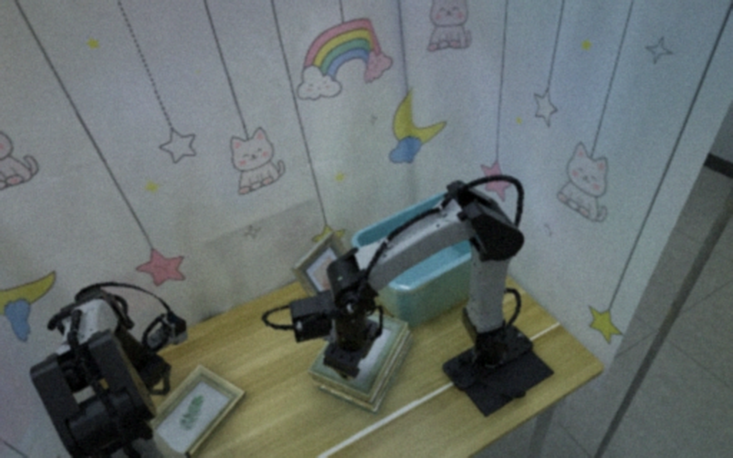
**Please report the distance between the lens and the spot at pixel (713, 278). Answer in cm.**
203.4cm

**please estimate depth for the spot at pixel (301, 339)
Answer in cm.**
76.0cm

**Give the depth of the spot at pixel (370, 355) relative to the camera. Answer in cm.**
98.5cm

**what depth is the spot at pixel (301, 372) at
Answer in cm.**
102.8cm

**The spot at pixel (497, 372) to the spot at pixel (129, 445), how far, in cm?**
70.3cm

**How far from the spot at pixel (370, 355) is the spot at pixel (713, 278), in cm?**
184.2cm

